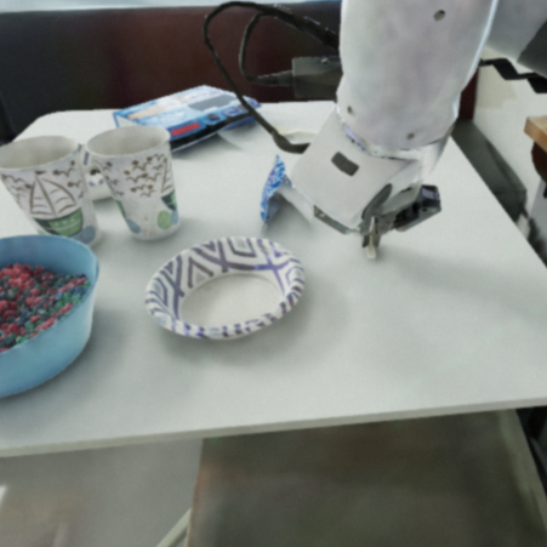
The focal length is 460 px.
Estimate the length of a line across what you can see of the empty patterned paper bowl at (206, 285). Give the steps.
Real span: about 14.8 cm
Opposite edges: (146, 308), (302, 269)
Span in the image = sqrt((302 - 146)^2 + (308 - 269)^2) = 161 px
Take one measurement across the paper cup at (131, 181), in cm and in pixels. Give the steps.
Real span: about 13.2 cm
Opposite edges: (126, 126), (137, 238)
Span in the image = sqrt((137 - 126)^2 + (238 - 126)^2) = 113 px
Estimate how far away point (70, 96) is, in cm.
137.8
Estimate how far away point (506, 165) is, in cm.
129.0
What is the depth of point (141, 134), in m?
0.55
